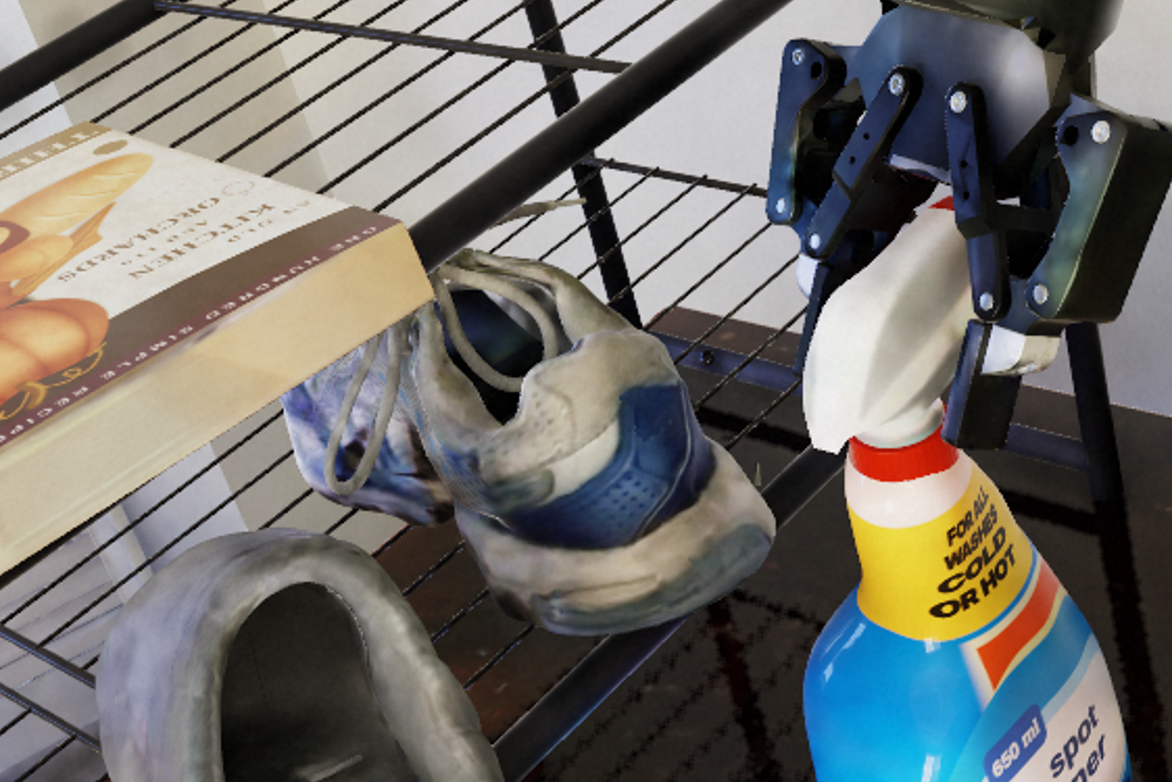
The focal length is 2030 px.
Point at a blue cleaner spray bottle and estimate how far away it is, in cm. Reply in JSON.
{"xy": [985, 778], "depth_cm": 63.2}
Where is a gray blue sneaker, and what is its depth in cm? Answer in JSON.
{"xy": [584, 405], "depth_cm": 63.5}
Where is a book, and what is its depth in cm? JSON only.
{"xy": [67, 265], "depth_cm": 56.0}
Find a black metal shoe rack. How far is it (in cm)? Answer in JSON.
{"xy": [109, 28], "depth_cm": 81.6}
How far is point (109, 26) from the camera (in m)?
0.816
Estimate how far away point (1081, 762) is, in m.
0.666
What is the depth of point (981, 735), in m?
0.628
